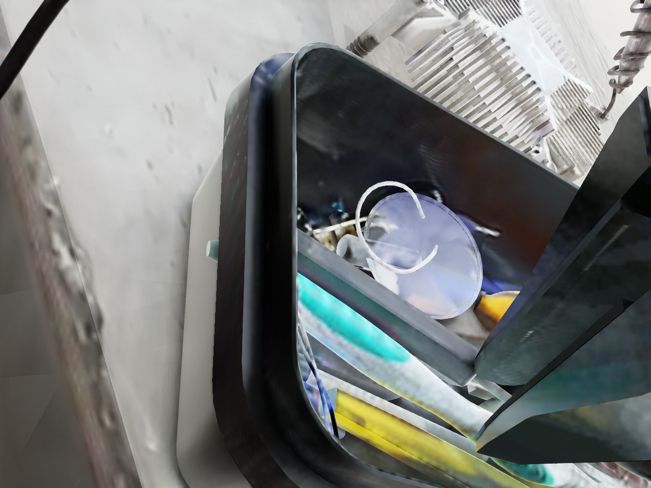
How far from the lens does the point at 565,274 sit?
0.202 m

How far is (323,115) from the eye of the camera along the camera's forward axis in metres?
0.238

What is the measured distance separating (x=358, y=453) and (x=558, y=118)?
0.479ft

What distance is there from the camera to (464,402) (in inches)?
9.05

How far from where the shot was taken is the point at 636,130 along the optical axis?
7.50 inches

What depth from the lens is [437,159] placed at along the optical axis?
0.256m

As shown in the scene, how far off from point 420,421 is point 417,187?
0.066 metres

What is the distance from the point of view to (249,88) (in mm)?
207

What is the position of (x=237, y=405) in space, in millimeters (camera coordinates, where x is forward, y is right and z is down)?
(167, -16, 30)

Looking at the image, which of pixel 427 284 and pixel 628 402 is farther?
pixel 427 284

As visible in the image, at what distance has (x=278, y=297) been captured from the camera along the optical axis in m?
0.174

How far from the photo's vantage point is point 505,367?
22.9 centimetres

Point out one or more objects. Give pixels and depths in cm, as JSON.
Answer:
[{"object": "silver heatsink", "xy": [502, 88], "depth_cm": 31.1}, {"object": "translucent purple disc", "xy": [439, 278], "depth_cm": 25.6}]

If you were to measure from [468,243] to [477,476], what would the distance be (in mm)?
66

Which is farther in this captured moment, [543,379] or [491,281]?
[491,281]

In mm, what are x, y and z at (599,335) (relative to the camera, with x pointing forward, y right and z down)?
(178, 54, 18)

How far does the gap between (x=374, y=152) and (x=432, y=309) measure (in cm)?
4.6

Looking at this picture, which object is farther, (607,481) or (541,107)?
(541,107)
